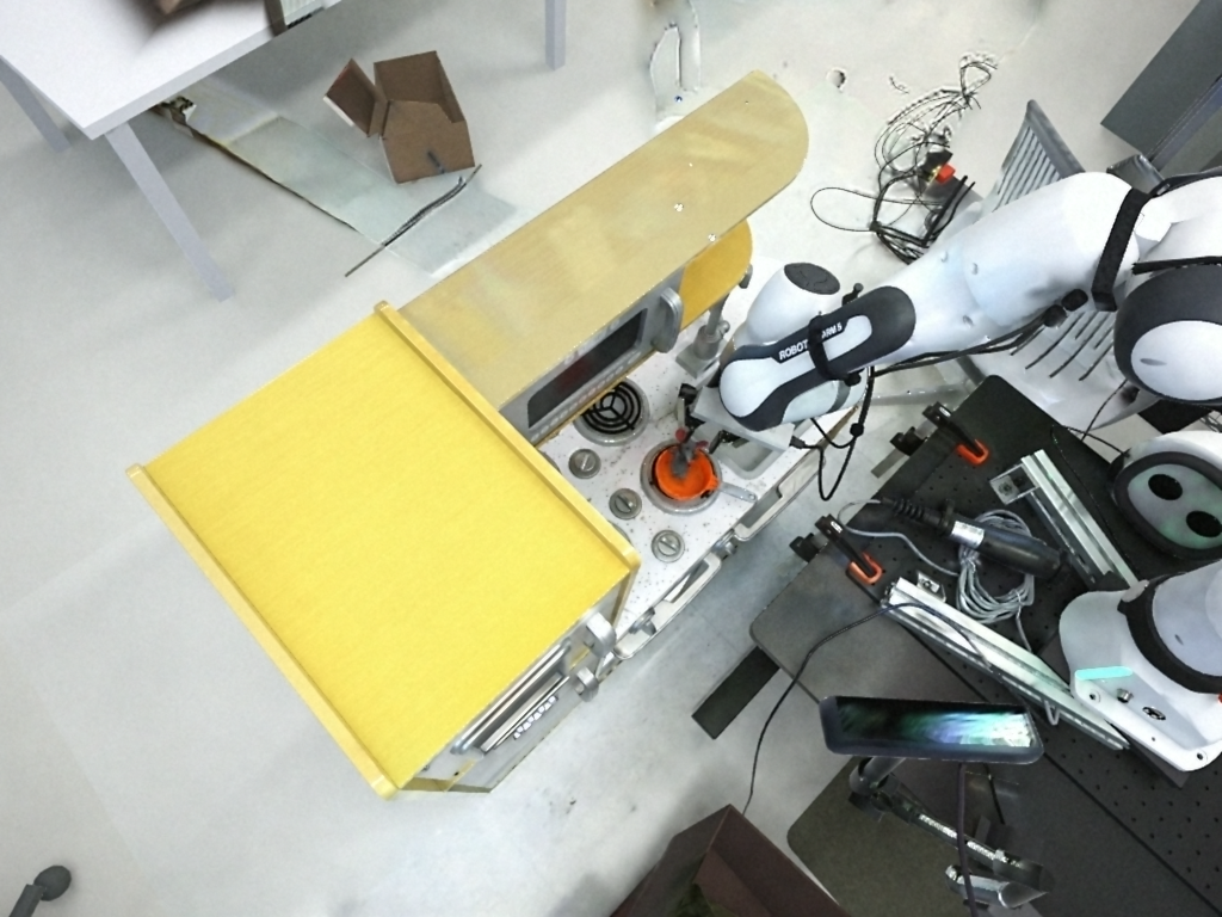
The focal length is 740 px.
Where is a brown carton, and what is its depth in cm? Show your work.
Location: (412, 94)
Endpoints: (383, 61), (411, 181)
Size in the image = √((411 - 383)² + (181 - 61)²) = 123 px
Actual size ≈ 35.2 cm
Distance = focal length · actual size / size in the image = 740 · 35.2 / 123 = 211.8 cm
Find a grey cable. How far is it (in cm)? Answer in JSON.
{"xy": [966, 558], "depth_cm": 99.4}
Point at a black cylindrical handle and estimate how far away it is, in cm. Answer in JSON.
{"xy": [1036, 554], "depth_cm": 98.1}
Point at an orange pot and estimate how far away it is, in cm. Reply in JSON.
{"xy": [697, 475], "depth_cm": 118.6}
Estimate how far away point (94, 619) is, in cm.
158.7
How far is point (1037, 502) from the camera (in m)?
1.049
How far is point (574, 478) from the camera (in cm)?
119.1
